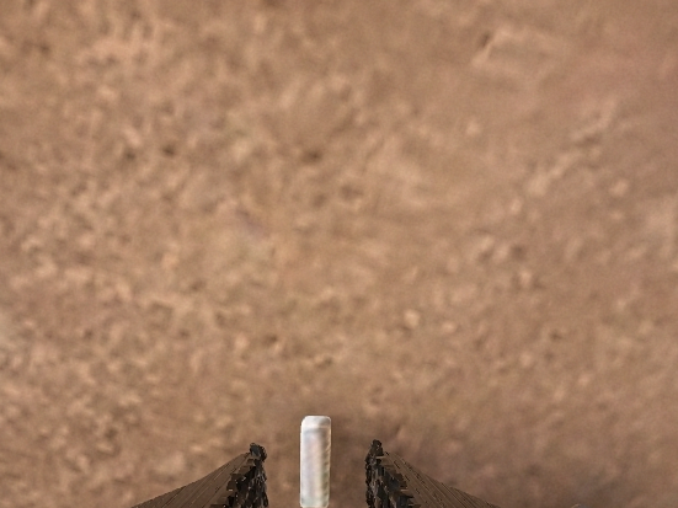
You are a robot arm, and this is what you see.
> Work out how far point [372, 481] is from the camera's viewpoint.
13.2cm.
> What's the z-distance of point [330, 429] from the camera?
14.4cm.
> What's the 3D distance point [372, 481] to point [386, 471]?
2.4cm.
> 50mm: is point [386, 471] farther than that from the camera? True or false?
True.
